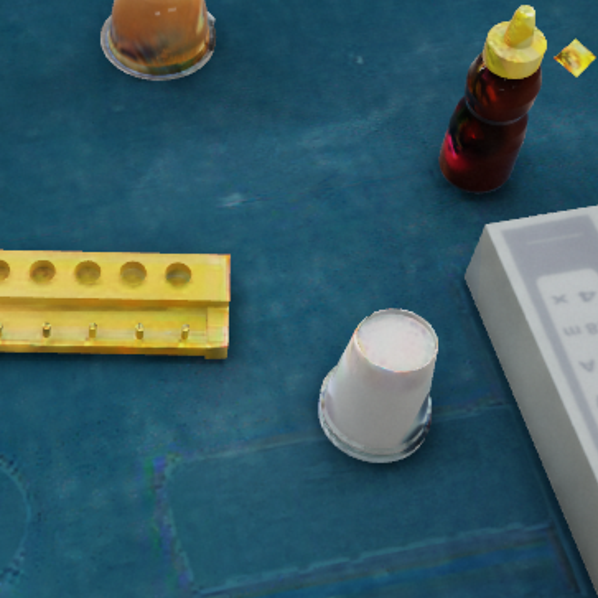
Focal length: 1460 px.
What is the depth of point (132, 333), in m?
1.00
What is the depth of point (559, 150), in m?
1.09
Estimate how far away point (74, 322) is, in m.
1.00
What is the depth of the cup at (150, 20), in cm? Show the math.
Actual size ≈ 8.8 cm
Edges: (113, 4), (213, 48)
Size in the image = √((213 − 113)² + (48 − 4)²) = 109 px
Distance = focal length × actual size / size in the image = 1460 × 8.8 / 109 = 117.9 cm
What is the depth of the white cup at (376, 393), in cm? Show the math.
Actual size ≈ 9.6 cm
Edges: (370, 452), (385, 309)
Size in the image = √((385 − 370)² + (452 − 309)²) = 144 px
Distance = focal length × actual size / size in the image = 1460 × 9.6 / 144 = 97.3 cm
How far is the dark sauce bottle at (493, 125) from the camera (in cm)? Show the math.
Actual size ≈ 5.2 cm
Edges: (453, 113), (525, 136)
Size in the image = √((525 − 453)² + (136 − 113)²) = 76 px
Distance = focal length × actual size / size in the image = 1460 × 5.2 / 76 = 99.9 cm
